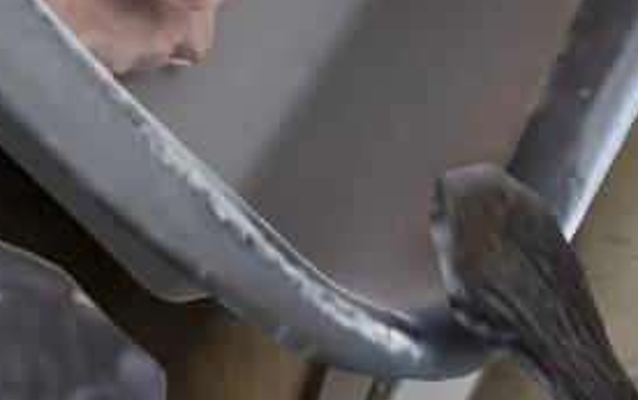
Prompt: Could you check which is nearer to the camera, the surface at [174, 213] or the surface at [585, 260]?
Response: the surface at [174, 213]

Prompt: With the surface at [172, 287] as zero, what's the depth of the surface at [627, 163], in mm?
Response: 144 mm

Prompt: How far does the camera sit from the surface at [364, 396], in mm?
Response: 818 mm

Prompt: I'd like the distance from the camera to the surface at [128, 163]. [mm]
Response: 696 mm

Prompt: Measure the surface at [172, 287] to the surface at [585, 260], straight line. [mm]
Response: 140 mm

Prompt: I'd like the distance from the camera to the surface at [209, 271]. [mm]
Response: 703 mm

Prompt: How long would a straight line from the surface at [627, 163] to the surface at [209, 271] be, in mm?
Response: 225 mm

Prompt: Kindly provide the distance between the surface at [174, 213] and the surface at [364, 396]. [mm]
Response: 127 mm

